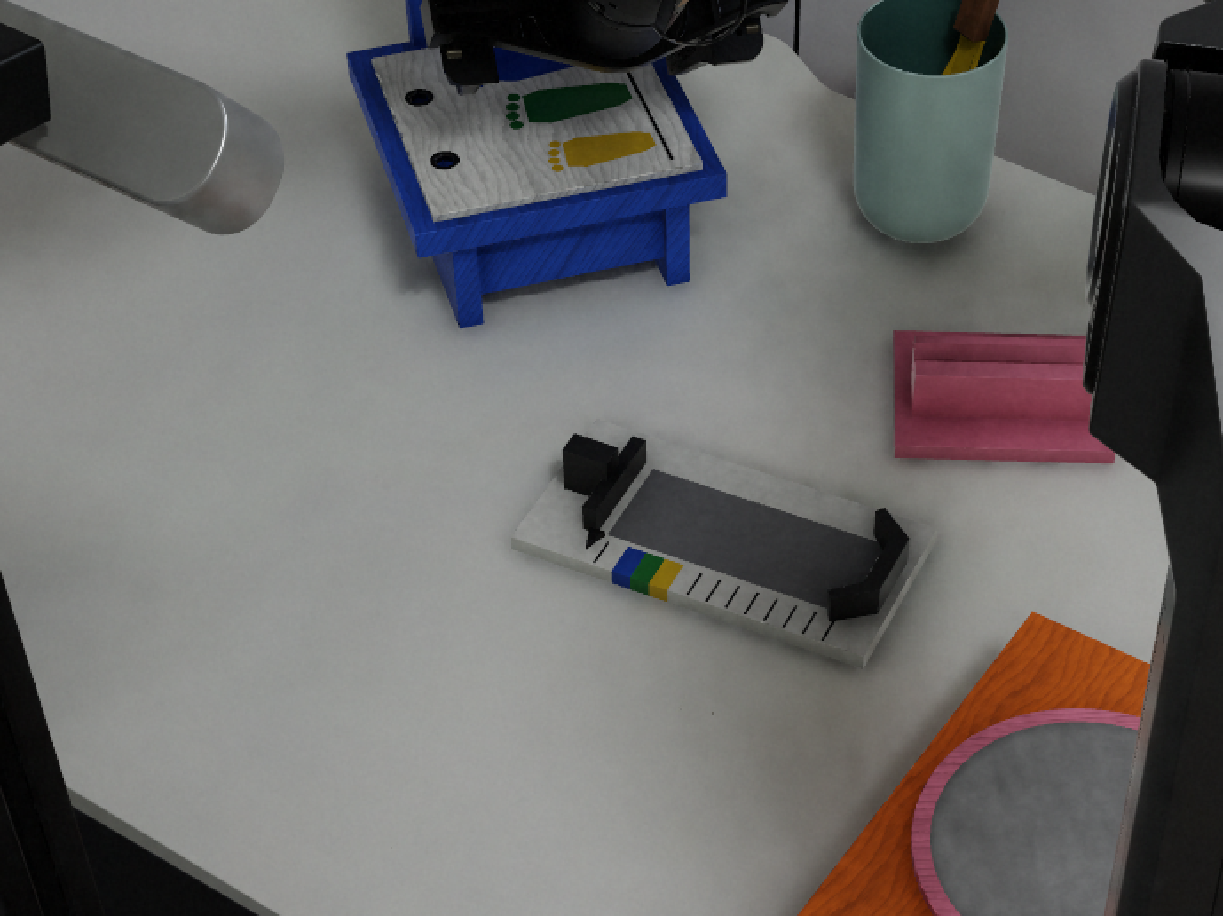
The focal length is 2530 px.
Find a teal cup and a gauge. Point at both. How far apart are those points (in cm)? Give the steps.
Teal cup: pixel (931, 165), depth ≈ 120.8 cm
Gauge: pixel (773, 572), depth ≈ 109.6 cm
Difference in the image plane ≈ 21.3 cm
Depth difference = 120.8 - 109.6 = 11.2 cm
Total distance = √(difference in the image plane² + depth difference²) = √(21.3² + 11.2²) = 24.1 cm
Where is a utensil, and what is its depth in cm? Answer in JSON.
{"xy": [987, 0], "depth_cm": 119.0}
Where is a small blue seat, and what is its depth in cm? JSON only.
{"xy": [489, 240], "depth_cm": 117.5}
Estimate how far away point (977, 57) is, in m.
1.213
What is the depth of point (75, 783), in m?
1.029
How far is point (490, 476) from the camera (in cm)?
114.8
